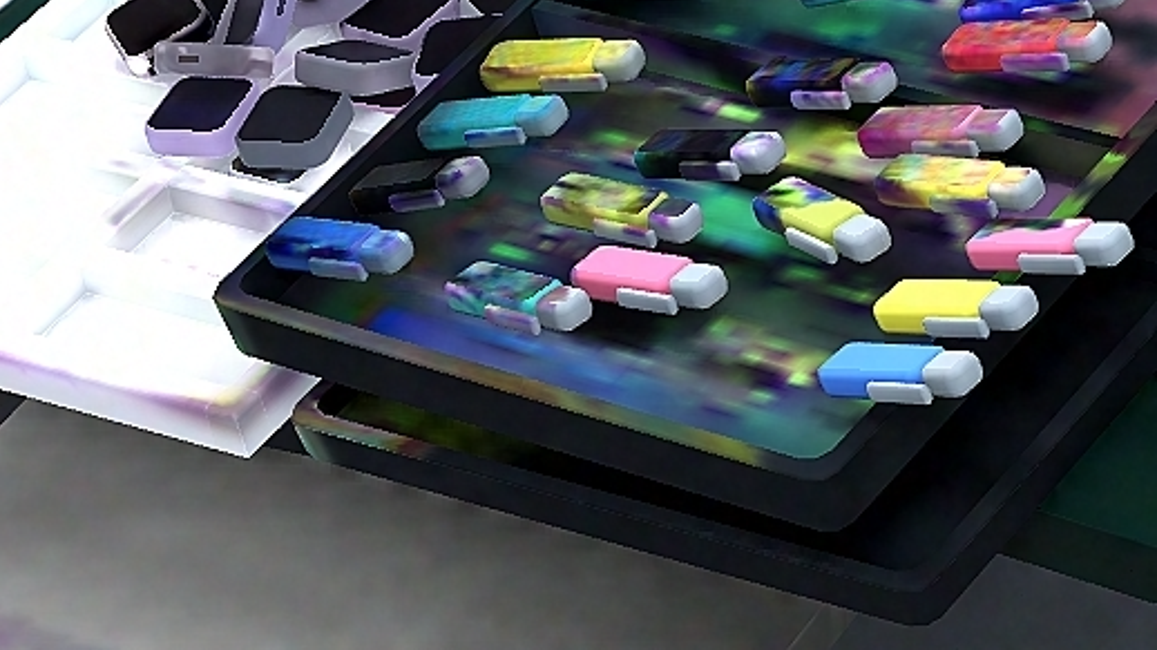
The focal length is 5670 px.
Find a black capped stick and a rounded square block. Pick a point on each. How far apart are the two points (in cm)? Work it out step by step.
Black capped stick: at (374, 190), depth ≈ 250.1 cm
Rounded square block: at (302, 123), depth ≈ 268.1 cm
Difference in the image plane ≈ 4.3 cm
Depth difference = 268.1 - 250.1 = 18.0 cm
Total distance = sqrt(difference in the image plane^2 + depth difference^2) = sqrt(4.3^2 + 18.0^2) = 18.5 cm
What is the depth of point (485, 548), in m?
3.054
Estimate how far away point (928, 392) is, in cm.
223.7
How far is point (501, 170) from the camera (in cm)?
254.5
